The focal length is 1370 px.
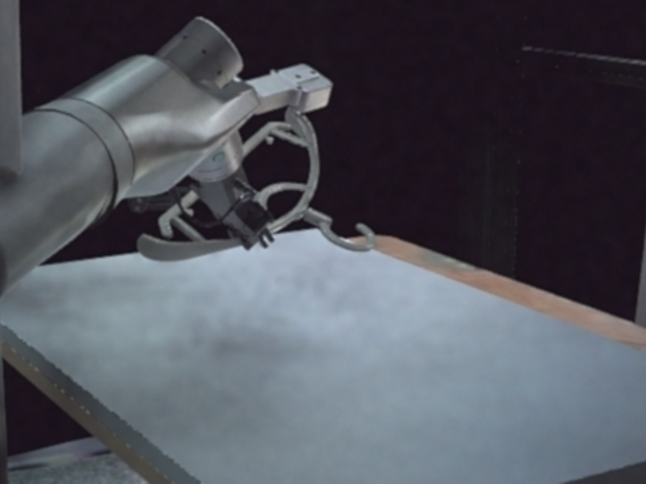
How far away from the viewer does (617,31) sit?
8.655 feet

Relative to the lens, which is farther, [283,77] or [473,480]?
[283,77]

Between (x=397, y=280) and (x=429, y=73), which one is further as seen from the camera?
(x=429, y=73)

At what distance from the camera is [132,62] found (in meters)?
1.043

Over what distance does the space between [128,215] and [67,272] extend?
0.912m

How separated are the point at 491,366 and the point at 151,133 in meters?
0.432

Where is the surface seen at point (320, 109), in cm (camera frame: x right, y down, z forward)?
(-0.4, -25.9, 266.7)

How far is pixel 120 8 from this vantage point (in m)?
2.401

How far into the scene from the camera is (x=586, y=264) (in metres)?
2.758

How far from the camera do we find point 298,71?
1.274 metres

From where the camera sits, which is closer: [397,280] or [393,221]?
[397,280]

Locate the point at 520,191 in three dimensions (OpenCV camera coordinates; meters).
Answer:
(0.411, -0.105, 2.850)

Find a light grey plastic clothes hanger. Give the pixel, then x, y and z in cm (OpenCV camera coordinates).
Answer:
[323, 222], at (0.1, -2.1, 144.0)

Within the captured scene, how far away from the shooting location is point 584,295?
2.769m

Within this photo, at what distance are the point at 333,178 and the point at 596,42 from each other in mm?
580

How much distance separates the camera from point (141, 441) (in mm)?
1093

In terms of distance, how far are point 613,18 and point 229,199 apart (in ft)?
5.158

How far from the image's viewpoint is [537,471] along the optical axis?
1.023 m
